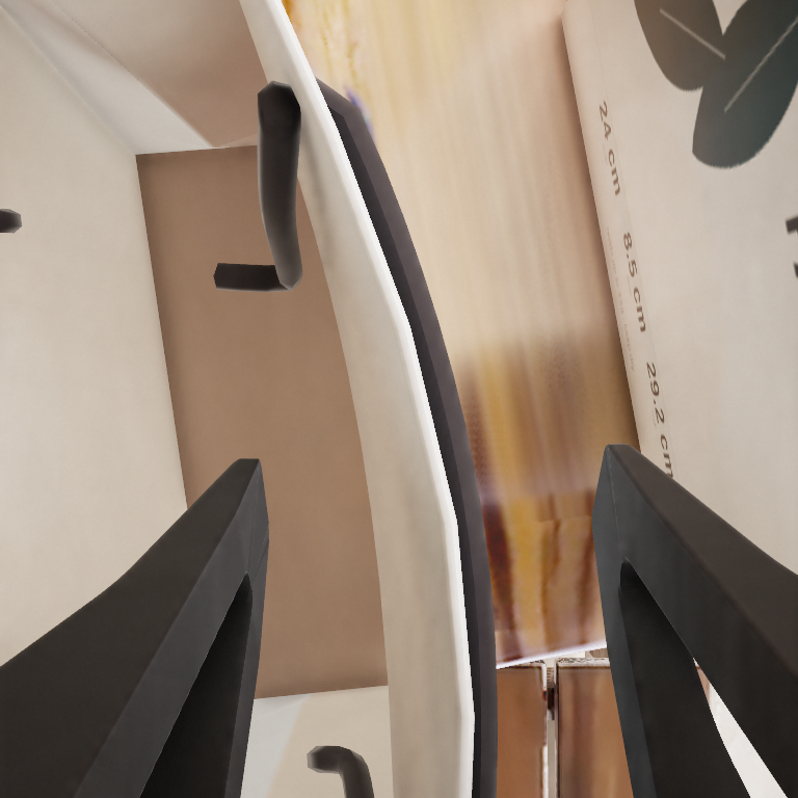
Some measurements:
does the gripper's pointing line pass within 4 centimeters of point (604, 2)
no
Along the gripper's pointing direction, would point (59, 591) lie beyond a 10 centimeters advance?
no
What's the approach distance from the fingertips to point (126, 187)?
about 24.3 centimeters
